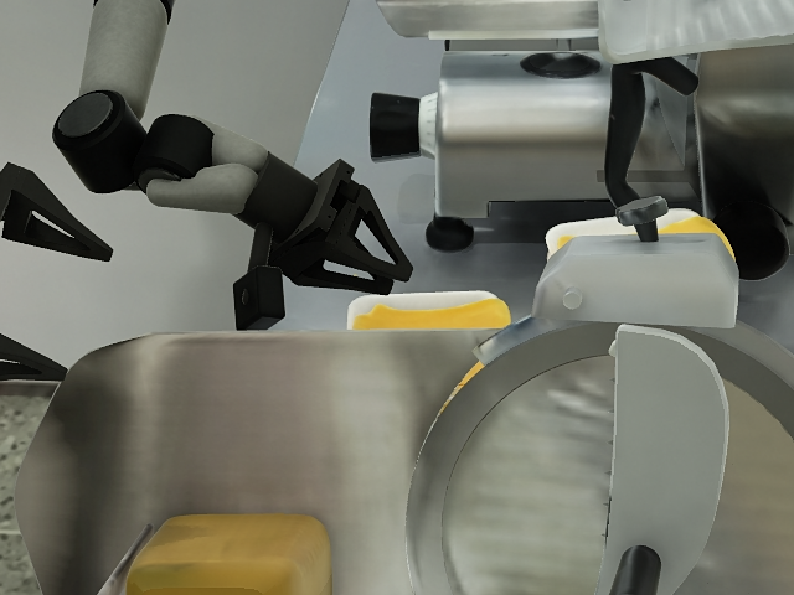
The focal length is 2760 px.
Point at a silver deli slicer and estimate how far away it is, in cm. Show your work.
Pixel: (645, 542)
Endpoints: (612, 459), (724, 466)
Size in the image = sqrt((724 - 612)^2 + (466 - 459)^2) = 112 px
Physical size: about 6.7 cm
Depth = focal length * physical size / size in the image = 2760 * 6.7 / 112 = 165.1 cm
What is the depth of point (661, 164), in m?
2.42
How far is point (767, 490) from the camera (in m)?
1.82
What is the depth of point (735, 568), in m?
1.84
